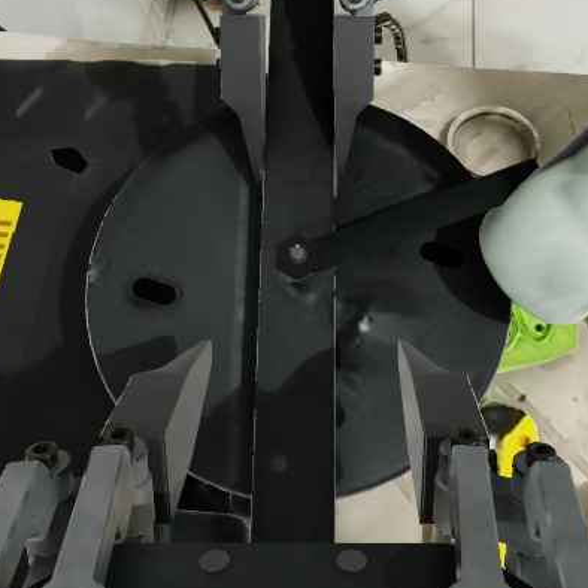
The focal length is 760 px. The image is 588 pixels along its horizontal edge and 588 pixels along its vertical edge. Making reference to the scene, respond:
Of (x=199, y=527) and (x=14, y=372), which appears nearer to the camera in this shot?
(x=199, y=527)

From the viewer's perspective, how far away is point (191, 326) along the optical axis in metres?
0.250

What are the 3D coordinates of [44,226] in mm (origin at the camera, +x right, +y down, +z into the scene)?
(-115, -32, 354)

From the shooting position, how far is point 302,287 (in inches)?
9.30

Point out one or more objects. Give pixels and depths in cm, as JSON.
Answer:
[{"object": "tape roll", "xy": [467, 115], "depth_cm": 46.8}]

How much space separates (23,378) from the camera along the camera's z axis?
0.326 meters

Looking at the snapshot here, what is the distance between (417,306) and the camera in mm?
248

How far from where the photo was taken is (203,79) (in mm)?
383

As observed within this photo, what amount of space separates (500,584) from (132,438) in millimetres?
70

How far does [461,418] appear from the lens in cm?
15.2

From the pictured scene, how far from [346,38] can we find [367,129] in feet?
0.150

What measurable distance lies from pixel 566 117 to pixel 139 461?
1.377 feet

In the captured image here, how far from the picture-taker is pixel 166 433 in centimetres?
15.0

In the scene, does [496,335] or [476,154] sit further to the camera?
[476,154]

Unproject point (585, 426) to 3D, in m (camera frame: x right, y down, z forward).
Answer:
(0.155, 0.070, 0.401)

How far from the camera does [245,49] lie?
0.762ft

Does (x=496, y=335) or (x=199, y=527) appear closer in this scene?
(x=496, y=335)

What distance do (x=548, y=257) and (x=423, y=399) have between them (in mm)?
72
